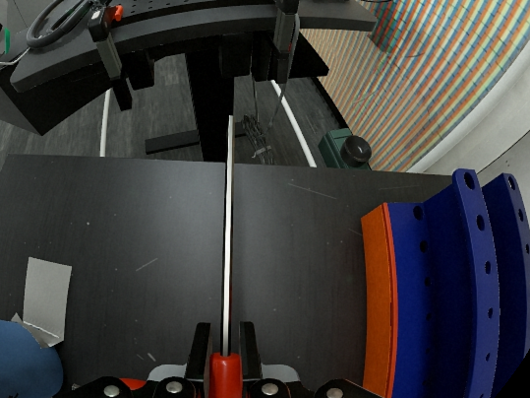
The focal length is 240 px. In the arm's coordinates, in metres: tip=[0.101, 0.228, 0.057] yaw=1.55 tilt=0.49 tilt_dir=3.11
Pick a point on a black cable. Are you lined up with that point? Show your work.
Black cable: pixel (59, 31)
Going straight down, the gripper lands at: (226, 326)
Gap right in the picture ≈ -0.246 m
Gap up in the picture ≈ 0.313 m
Picture right, in the arm's axes = (cos(yaw), sin(yaw)) = (cos(1.55), sin(1.55)) = (0.021, 1.000)
Picture up, in the arm's axes = (-sin(yaw), cos(yaw)) = (-1.000, 0.021)
Move = gap right · picture right + gap up · picture up = -0.246 · (0.021, 1.000) + 0.313 · (-1.000, 0.021) = (-0.318, -0.239) m
Goal = tip + move = (0.101, 0.228) + (-0.318, -0.239) = (-0.217, -0.011) m
Length of the move = √((-0.318)² + (-0.239)²) = 0.398 m
Lined up (within 0.02 m)? 0.398 ≥ 0.02, so no
